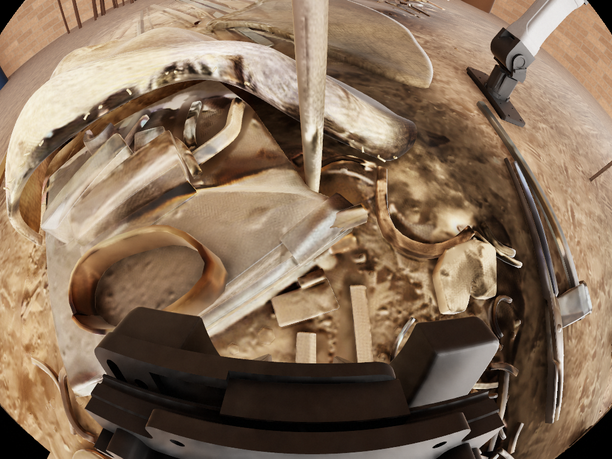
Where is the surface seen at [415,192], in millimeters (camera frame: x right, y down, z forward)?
(120, -41, 253)

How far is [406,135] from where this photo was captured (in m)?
0.264

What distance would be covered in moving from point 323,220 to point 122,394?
0.443ft

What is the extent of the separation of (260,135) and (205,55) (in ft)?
0.281

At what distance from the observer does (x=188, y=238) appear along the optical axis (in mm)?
125

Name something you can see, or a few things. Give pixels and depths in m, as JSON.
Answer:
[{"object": "oval brown metal ring", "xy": [93, 257], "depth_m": 0.123}, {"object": "long pale pole", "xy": [309, 64], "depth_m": 0.110}, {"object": "pale beige scrap", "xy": [456, 277], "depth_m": 0.198}, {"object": "hammer", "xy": [578, 291], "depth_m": 0.188}, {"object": "flat tan rectangular plate", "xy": [293, 310], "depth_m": 0.196}, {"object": "short flat strip", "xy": [308, 343], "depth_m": 0.183}]

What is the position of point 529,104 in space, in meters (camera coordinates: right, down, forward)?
(0.621, -0.348, 0.432)

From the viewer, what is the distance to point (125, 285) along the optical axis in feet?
0.469

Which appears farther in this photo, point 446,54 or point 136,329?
point 446,54

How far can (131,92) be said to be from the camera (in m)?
0.142

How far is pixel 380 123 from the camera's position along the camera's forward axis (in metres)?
0.237

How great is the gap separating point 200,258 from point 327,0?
6.41 inches

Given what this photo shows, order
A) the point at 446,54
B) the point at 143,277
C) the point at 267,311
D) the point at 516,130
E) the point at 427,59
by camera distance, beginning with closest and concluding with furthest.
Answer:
the point at 143,277 < the point at 267,311 < the point at 516,130 < the point at 427,59 < the point at 446,54

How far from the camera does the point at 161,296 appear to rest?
0.462 ft

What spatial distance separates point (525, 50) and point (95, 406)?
0.624 metres

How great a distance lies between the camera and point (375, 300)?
20.6 cm

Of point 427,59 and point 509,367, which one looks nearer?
point 509,367

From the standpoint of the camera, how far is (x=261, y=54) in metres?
0.174
